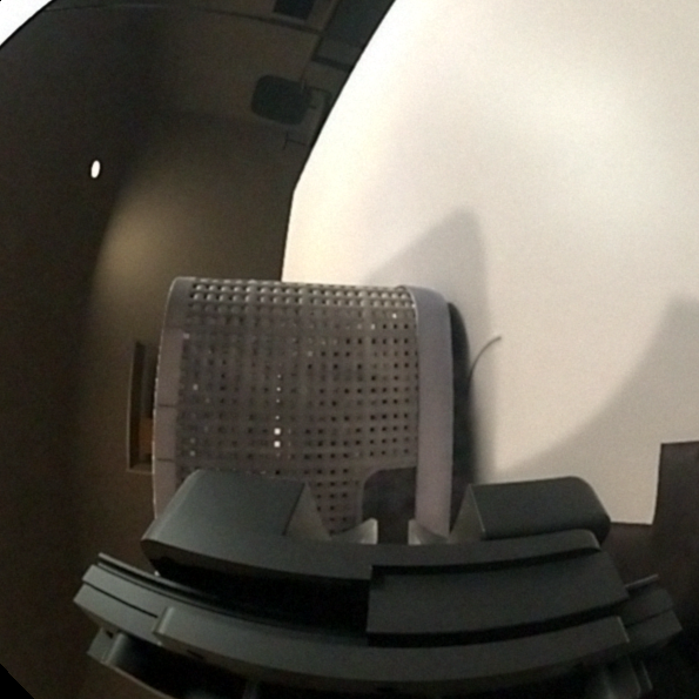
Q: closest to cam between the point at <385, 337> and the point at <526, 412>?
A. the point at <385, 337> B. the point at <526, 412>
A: B
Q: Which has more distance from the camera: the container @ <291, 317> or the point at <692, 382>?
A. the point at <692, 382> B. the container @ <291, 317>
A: B
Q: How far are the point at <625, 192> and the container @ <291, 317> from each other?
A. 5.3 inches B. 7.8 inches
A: A
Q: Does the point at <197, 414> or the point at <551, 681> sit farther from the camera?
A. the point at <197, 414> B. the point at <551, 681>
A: A
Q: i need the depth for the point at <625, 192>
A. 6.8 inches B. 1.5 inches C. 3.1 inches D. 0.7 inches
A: C
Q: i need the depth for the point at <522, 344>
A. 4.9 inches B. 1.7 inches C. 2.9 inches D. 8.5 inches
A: A
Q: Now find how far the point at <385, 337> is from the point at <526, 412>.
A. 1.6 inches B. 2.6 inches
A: B
